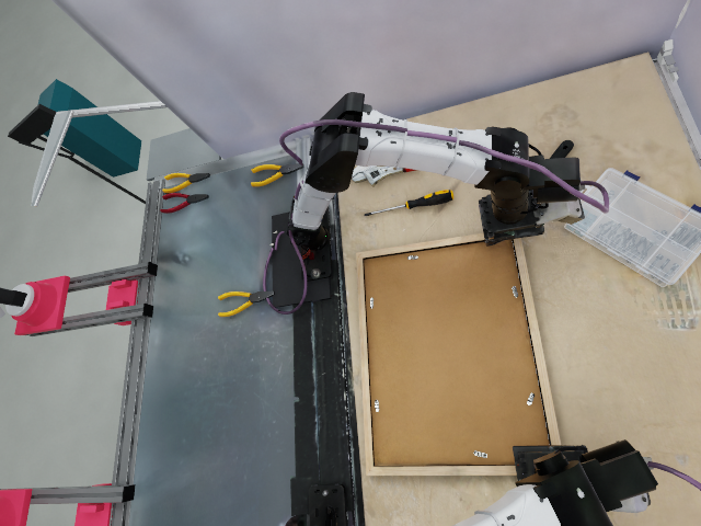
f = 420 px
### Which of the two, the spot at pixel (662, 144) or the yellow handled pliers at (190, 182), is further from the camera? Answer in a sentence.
I think the yellow handled pliers at (190, 182).

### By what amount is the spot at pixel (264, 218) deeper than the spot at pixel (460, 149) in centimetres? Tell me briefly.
Something like 49.1 centimeters.

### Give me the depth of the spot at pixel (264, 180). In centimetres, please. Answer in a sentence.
The camera is 107.1 centimeters from the spot at pixel (264, 180).

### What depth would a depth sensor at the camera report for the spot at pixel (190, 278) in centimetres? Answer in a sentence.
The camera is 106.2 centimeters from the spot at pixel (190, 278).

